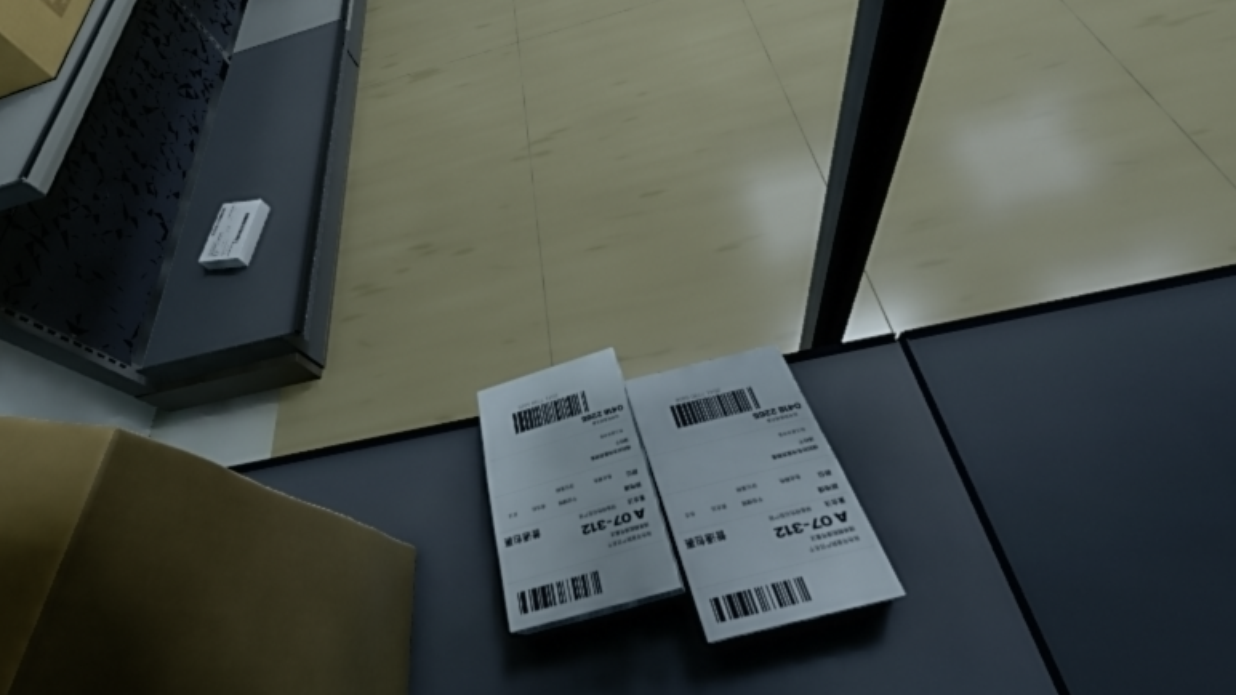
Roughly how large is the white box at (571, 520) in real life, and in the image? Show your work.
True span: about 15.8 cm
Endpoints: (530, 375), (599, 616)
Span in pixels = sqrt((599 - 530)^2 + (616 - 375)^2) = 251 px
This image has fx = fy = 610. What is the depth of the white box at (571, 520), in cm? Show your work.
Depth = focal length * true span / span in pixels = 610 * 15.8 / 251 = 38.4 cm
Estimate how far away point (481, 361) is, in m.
1.23
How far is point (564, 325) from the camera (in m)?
1.22
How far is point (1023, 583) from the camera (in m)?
0.33
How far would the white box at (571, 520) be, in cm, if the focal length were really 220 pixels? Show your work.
Depth = focal length * true span / span in pixels = 220 * 15.8 / 251 = 13.8 cm
